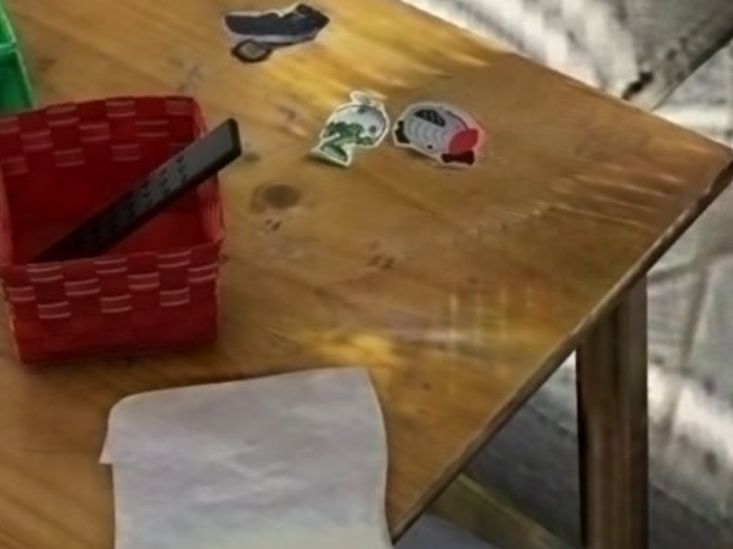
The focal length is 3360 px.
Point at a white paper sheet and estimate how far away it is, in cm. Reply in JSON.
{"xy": [221, 468], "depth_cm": 183.3}
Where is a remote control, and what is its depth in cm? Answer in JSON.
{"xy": [80, 243], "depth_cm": 191.4}
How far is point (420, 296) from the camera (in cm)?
191.9
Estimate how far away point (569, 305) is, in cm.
190.7
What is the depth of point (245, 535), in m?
1.796
